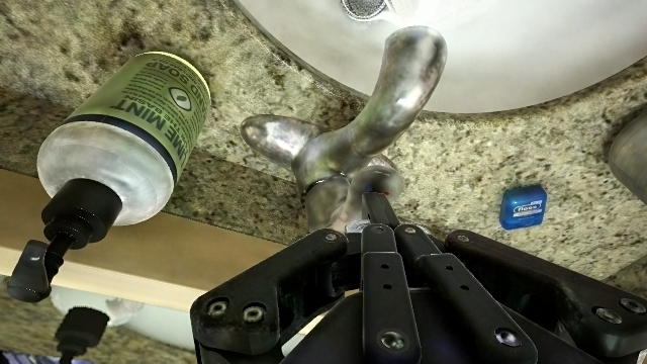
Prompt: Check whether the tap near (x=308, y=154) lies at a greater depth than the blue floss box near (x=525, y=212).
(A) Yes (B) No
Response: B

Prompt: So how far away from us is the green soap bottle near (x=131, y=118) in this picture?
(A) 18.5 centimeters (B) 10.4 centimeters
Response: A

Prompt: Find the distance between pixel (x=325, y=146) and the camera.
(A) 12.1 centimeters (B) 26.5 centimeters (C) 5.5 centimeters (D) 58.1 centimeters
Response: B

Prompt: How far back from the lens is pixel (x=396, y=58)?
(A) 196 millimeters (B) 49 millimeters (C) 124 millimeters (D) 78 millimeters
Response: A

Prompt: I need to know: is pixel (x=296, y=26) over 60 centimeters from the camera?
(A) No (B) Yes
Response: A

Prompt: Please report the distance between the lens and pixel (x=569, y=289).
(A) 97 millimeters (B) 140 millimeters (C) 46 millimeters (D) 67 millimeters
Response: A

